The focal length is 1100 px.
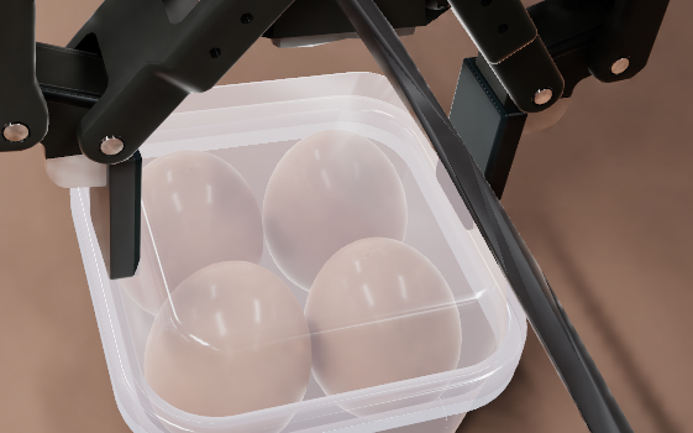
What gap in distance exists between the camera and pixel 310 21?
0.211m

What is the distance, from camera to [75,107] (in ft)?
0.686

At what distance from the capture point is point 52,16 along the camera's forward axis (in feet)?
1.298

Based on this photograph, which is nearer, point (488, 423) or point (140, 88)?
point (140, 88)

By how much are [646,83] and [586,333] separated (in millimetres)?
131

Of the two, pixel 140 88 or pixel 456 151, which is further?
pixel 140 88

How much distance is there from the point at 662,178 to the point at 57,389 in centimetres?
21.7

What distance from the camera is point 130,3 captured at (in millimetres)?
212

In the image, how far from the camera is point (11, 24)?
18.5 centimetres

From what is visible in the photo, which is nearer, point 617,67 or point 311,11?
point 311,11

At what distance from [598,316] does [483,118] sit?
4.12 inches

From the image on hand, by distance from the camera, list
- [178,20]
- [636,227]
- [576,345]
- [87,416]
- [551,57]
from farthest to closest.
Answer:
[636,227] → [87,416] → [551,57] → [178,20] → [576,345]

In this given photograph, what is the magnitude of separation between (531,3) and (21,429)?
268mm

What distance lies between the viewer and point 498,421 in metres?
0.303

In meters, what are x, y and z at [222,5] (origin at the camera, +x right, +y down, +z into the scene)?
(-0.022, -0.037, 0.193)

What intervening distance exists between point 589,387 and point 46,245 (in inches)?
8.58

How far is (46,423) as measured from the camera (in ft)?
0.928

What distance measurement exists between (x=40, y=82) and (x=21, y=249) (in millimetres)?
127

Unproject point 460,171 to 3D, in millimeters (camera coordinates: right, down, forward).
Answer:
(17, -7, 161)

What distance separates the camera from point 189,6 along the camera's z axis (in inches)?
8.37

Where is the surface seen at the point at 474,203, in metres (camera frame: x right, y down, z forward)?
(0.019, -0.002, 0.159)

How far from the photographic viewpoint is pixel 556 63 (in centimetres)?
24.6

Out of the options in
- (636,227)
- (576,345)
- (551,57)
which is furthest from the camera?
(636,227)
